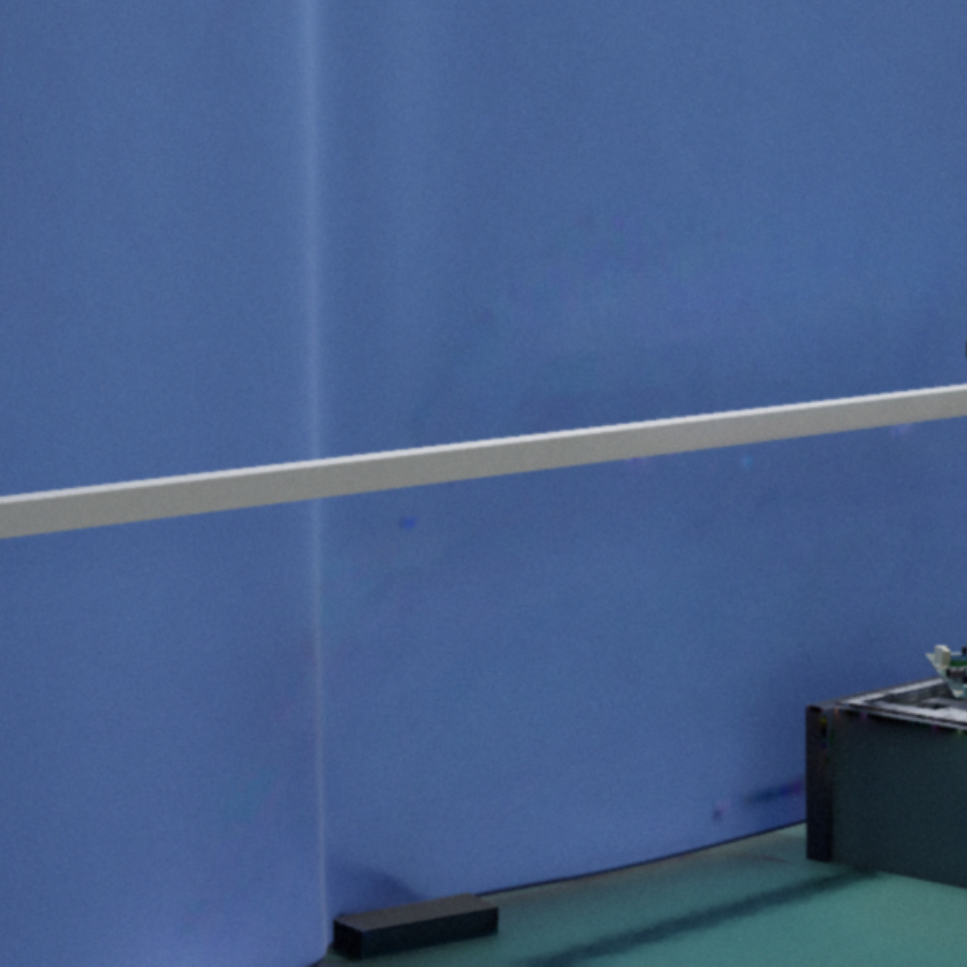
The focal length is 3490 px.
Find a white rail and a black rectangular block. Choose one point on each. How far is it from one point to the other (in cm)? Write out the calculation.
White rail: at (817, 419), depth: about 342.3 cm
Black rectangular block: at (443, 927), depth: about 319.6 cm
Difference across the image: about 57.8 cm
Depth difference = 342.3 - 319.6 = 22.7 cm
Distance = sqrt(difference across the image^2 + depth difference^2) = sqrt(57.8^2 + 22.7^2) = 62.1 cm
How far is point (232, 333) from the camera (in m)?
3.001
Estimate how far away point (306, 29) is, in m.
3.074
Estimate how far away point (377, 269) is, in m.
3.176
